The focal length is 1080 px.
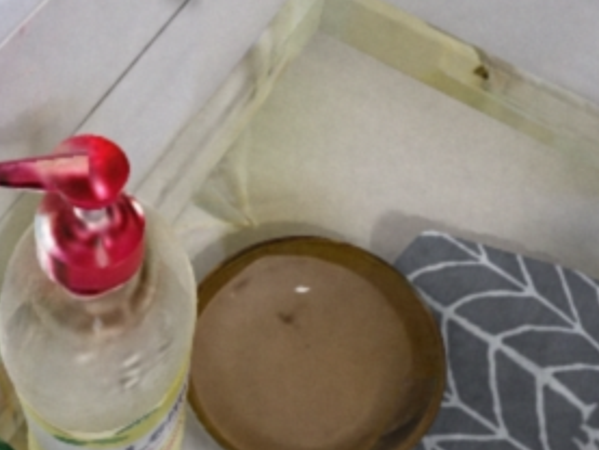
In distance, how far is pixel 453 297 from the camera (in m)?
0.59

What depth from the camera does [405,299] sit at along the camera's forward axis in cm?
59.7

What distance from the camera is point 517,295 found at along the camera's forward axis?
58.2 cm

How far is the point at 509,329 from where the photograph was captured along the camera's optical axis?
58.1cm

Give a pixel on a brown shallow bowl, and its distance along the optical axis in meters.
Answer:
(368, 388), 0.592 meters

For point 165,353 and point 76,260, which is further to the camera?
point 165,353

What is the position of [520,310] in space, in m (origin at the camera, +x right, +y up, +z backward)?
(0.116, -0.045, -0.579)

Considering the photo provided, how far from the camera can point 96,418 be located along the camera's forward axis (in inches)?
15.36

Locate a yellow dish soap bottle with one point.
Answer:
[120,442]

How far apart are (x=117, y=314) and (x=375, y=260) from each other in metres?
0.24

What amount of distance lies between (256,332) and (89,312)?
0.23 meters

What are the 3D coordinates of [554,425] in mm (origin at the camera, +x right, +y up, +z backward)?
(136, -107, -590)

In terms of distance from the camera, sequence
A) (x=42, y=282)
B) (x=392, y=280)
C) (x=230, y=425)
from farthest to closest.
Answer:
(x=392, y=280)
(x=230, y=425)
(x=42, y=282)

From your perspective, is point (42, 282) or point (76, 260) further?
point (42, 282)

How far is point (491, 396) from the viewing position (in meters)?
0.60

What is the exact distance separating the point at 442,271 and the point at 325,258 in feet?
0.21

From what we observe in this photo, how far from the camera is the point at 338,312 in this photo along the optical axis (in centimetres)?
61.2

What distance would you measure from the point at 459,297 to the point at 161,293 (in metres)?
0.24

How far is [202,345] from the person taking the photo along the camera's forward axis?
22.78 inches
